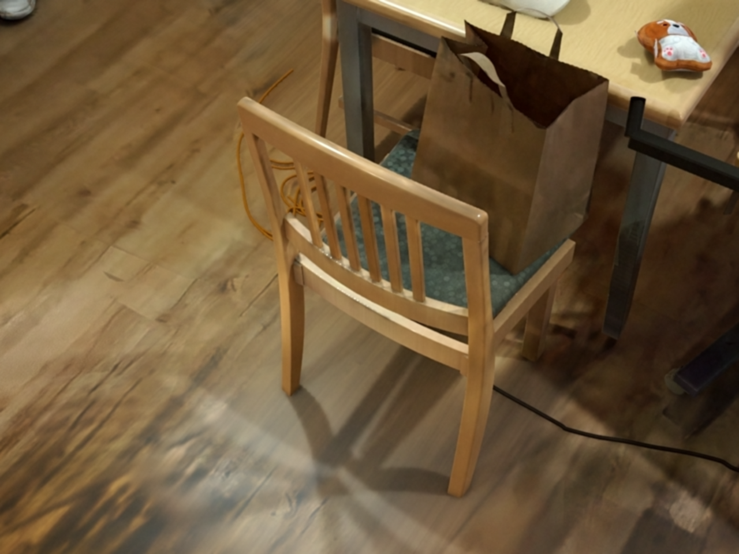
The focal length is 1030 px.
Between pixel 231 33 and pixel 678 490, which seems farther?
pixel 231 33

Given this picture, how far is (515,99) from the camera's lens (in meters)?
1.920

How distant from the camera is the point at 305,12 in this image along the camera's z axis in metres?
3.249

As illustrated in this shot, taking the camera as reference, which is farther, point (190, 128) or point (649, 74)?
point (190, 128)

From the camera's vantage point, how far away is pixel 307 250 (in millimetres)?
1899

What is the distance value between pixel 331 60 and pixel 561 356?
923 millimetres

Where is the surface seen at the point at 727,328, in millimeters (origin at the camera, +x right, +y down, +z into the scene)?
(846, 122, 2428)

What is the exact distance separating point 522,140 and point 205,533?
3.401 feet

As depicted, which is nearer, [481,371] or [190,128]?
[481,371]

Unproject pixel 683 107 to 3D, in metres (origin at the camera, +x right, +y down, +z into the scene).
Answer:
(0.545, -0.295, 1.786)

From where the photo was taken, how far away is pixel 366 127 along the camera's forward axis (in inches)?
91.34

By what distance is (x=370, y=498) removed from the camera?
7.074 feet

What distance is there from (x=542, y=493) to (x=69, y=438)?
103.3cm

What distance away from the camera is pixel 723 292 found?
249.7 cm

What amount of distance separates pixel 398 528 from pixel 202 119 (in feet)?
4.516

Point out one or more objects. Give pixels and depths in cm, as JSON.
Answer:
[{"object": "brown paper bag", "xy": [496, 147], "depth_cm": 179.2}, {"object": "plush toy", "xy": [657, 38], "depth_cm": 183.6}, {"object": "chair", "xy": [440, 267], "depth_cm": 196.0}]

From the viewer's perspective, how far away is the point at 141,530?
83.35 inches

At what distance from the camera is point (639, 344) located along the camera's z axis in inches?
94.57
